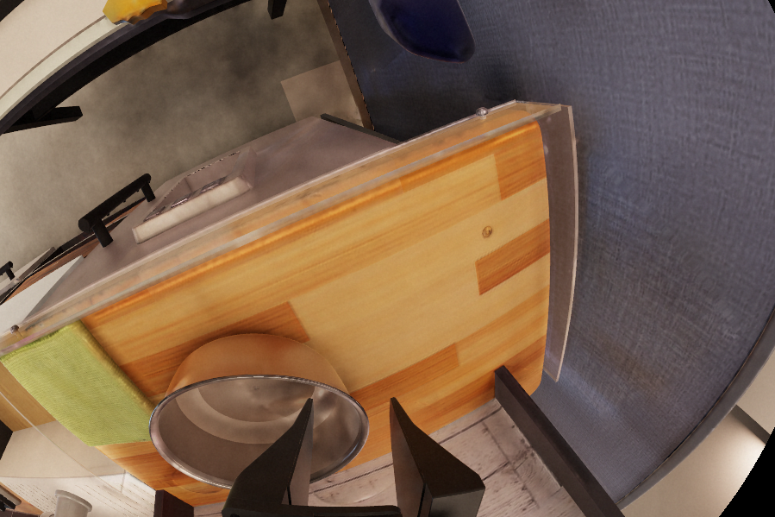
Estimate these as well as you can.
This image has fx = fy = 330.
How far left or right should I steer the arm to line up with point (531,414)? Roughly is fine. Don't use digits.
Right by five inches
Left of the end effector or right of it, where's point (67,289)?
Left
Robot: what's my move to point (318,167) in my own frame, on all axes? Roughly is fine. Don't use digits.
Left by one inch / up by five inches / forward by two inches
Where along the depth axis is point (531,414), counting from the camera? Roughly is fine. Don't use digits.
Seven inches
